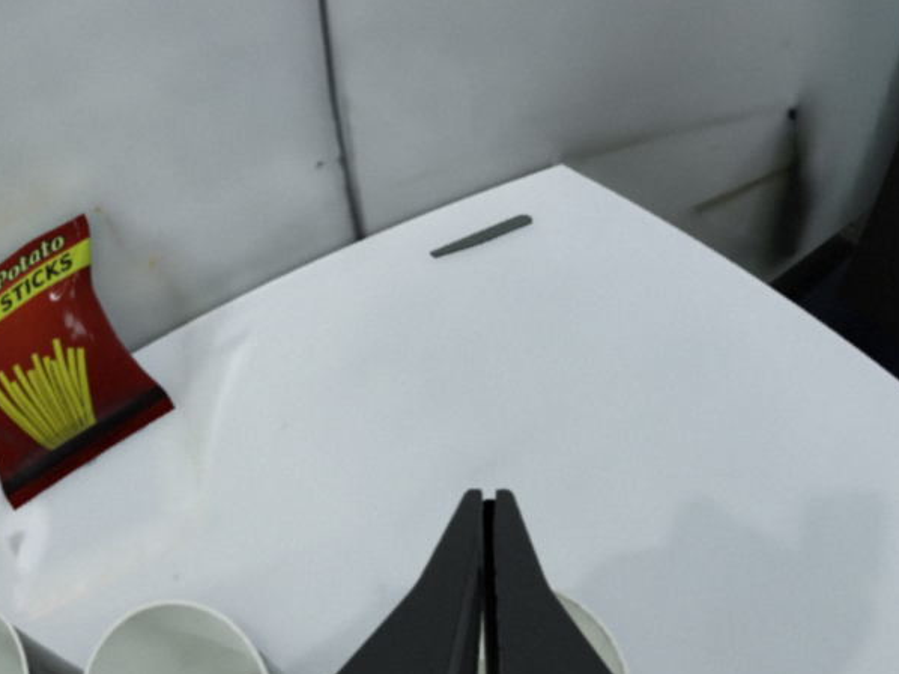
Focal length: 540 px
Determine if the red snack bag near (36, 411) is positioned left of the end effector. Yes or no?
Yes.
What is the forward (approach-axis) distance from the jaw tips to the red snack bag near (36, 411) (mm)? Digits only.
97
